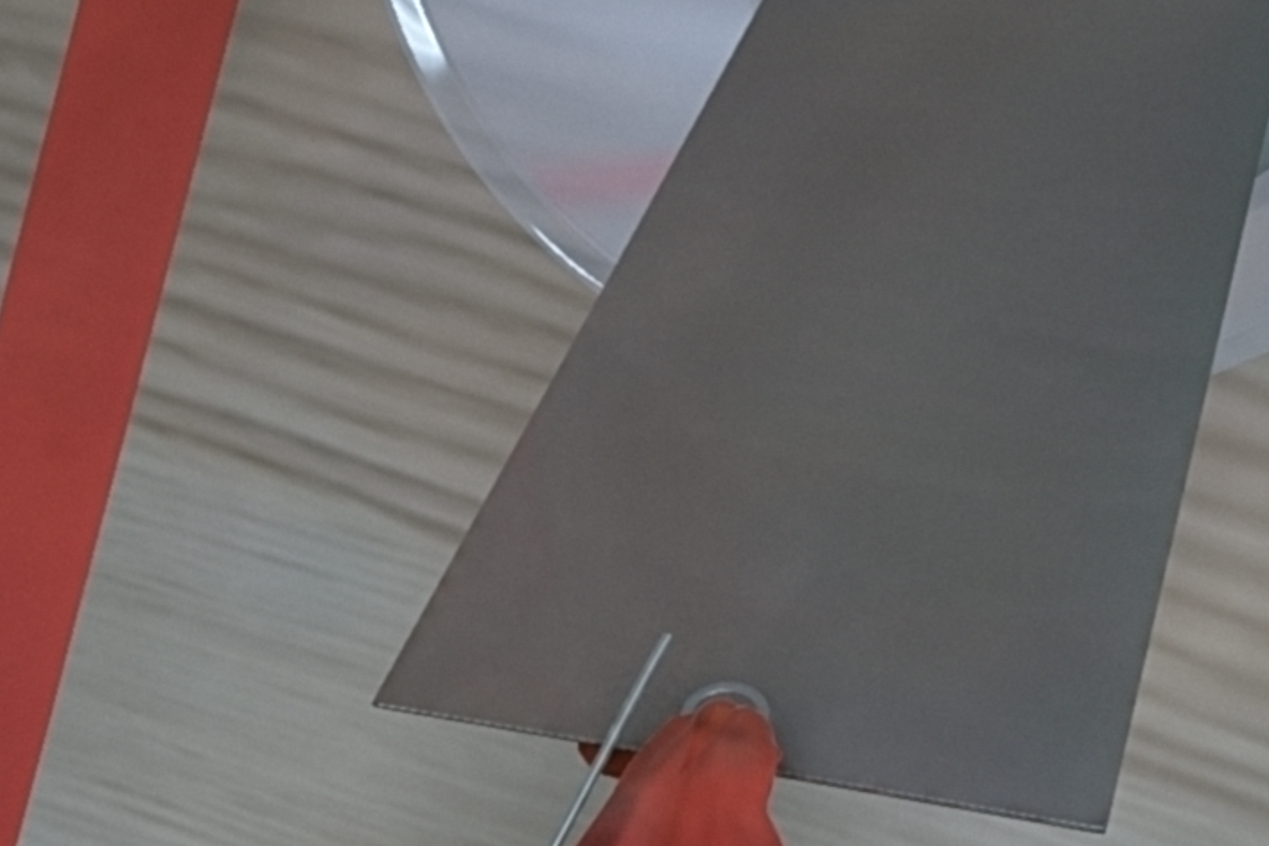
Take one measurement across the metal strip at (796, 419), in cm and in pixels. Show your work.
True span ≈ 4.4 cm
Endpoints: (560, 365), (1180, 507)
Span in the image = √((1180 - 560)² + (507 - 365)²) = 636 px
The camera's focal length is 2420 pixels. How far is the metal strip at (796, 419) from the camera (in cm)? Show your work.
Depth = focal length × true span / span in the image = 2420 × 4.4 / 636 = 16.7 cm
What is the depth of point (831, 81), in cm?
19.4
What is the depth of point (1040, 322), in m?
0.17
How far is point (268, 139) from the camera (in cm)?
28.1
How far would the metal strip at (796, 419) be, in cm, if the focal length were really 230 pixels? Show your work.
Depth = focal length × true span / span in the image = 230 × 4.4 / 636 = 1.6 cm
